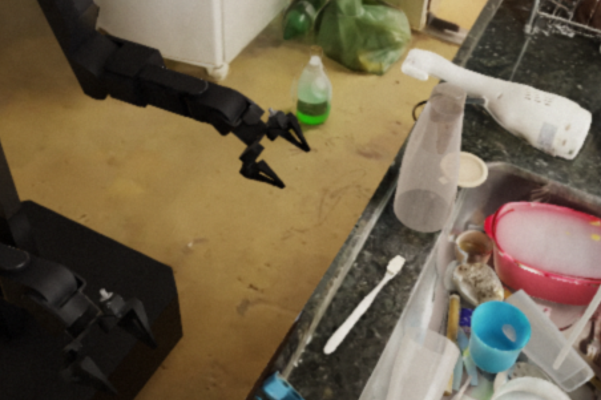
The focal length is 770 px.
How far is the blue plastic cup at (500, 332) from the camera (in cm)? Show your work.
Physical size ≈ 10.2 cm
Opposite edges: (498, 371), (502, 301)
Size in pixels = sqrt((502 - 498)^2 + (371 - 301)^2) = 70 px
Distance = focal length * physical size / size in pixels = 770 * 10.2 / 70 = 112.2 cm
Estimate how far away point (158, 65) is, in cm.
156.9
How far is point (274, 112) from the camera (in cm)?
143.1
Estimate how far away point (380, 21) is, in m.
3.161
